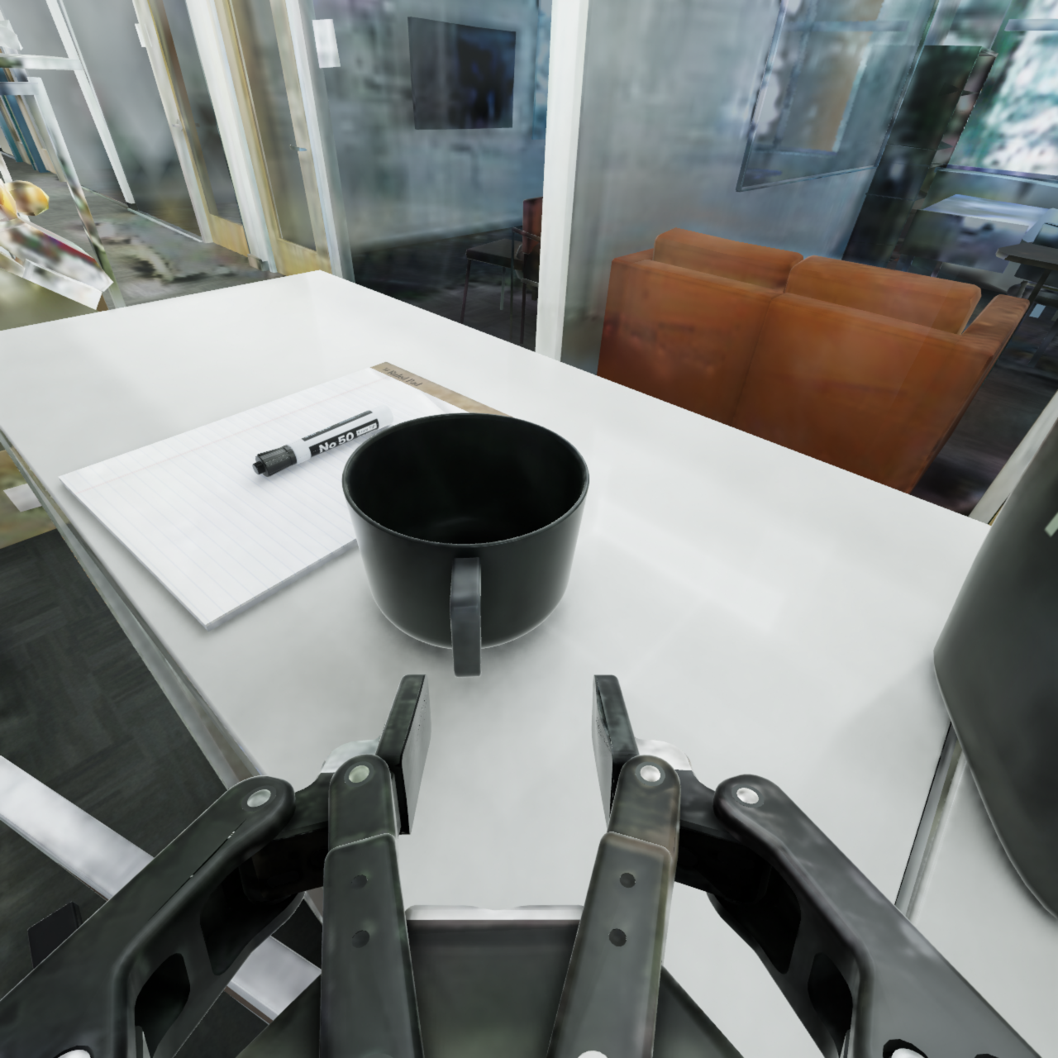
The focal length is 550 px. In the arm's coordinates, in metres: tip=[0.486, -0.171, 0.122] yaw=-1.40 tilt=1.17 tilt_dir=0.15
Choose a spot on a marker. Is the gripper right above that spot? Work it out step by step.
Marker: at (346, 435)
Spot straight below the gripper: (505, 838)
Error right in the image ≈ -0.137 m
Error up in the image ≈ 0.296 m
Image right, in the arm's axes = (cos(yaw), sin(yaw)) = (cos(-1.40), sin(-1.40)) = (0.170, -0.985)
Image up, in the arm's axes = (-sin(yaw), cos(yaw)) = (0.985, 0.170)
Move = error right · image right + error up · image up = -0.137 · (0.170, -0.985) + 0.296 · (0.985, 0.170) = (0.268, 0.185) m
New position = tip + move = (0.486, -0.171) + (0.268, 0.185) = (0.754, 0.014) m
Length of the move = √(0.268² + 0.185²) = 0.326 m
Lined up (within 0.02 m)? 0.326 ≥ 0.02, so no
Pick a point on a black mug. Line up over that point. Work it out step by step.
Black mug: at (459, 524)
Spot straight below the gripper: (505, 838)
Error right in the image ≈ -0.037 m
Error up in the image ≈ 0.196 m
Image right, in the arm's axes = (cos(yaw), sin(yaw)) = (cos(-1.40), sin(-1.40)) = (0.170, -0.985)
Image up, in the arm's axes = (-sin(yaw), cos(yaw)) = (0.985, 0.170)
Move = error right · image right + error up · image up = -0.037 · (0.170, -0.985) + 0.196 · (0.985, 0.170) = (0.187, 0.070) m
New position = tip + move = (0.486, -0.171) + (0.187, 0.070) = (0.673, -0.101) m
Length of the move = √(0.187² + 0.070²) = 0.200 m
Lined up before moving (within 0.02 m)? 0.200 ≥ 0.02, so no
